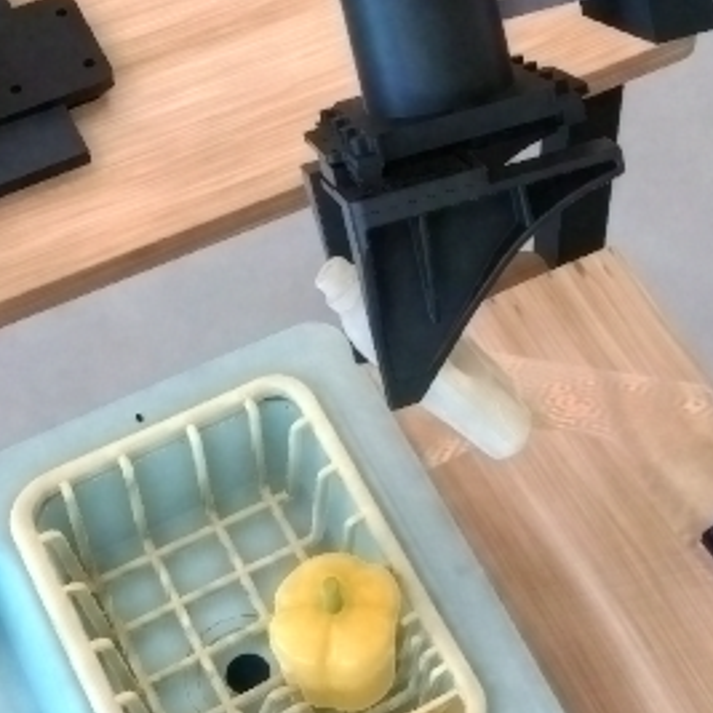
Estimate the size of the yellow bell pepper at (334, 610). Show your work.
Physical span ≈ 6.2 cm
Opposite edges: (328, 707), (339, 553)
Span in the image = √((339 − 328)² + (707 − 553)²) = 154 px
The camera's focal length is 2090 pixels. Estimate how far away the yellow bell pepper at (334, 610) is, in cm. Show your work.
Depth = focal length × physical span / span in the image = 2090 × 6.2 / 154 = 84.1 cm
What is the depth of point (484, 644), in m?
0.81
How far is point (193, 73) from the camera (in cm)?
112.0
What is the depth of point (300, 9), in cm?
115.5
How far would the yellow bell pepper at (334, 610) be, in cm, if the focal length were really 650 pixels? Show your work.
Depth = focal length × physical span / span in the image = 650 × 6.2 / 154 = 26.2 cm
